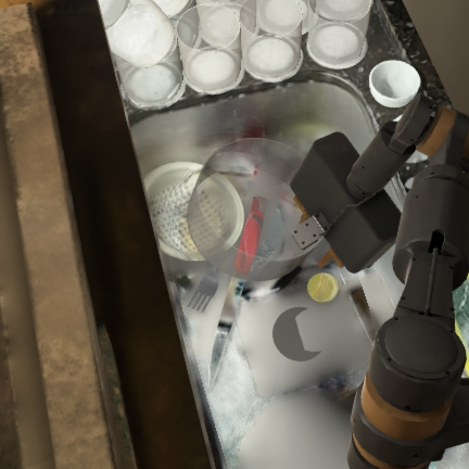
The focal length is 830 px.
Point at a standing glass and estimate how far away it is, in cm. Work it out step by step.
Position in the image: (214, 34)
Edge pixels: (204, 4), (217, 94)
Apparent size = sqrt((217 - 204)^2 + (94 - 4)^2) = 91 px
Actual size: about 11.4 cm
Distance from the camera = focal length * actual size / apparent size = 830 * 11.4 / 91 = 104.0 cm
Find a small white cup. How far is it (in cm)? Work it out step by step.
Position in the image: (387, 79)
Edge pixels: (369, 83), (419, 83)
Apparent size = 419 - 369 = 50 px
Actual size: about 6.4 cm
Distance from the camera = focal length * actual size / apparent size = 830 * 6.4 / 50 = 106.2 cm
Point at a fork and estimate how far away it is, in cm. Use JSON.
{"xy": [207, 282], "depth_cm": 113.8}
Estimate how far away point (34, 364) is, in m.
0.406
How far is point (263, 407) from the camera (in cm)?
106.1
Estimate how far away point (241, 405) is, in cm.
105.8
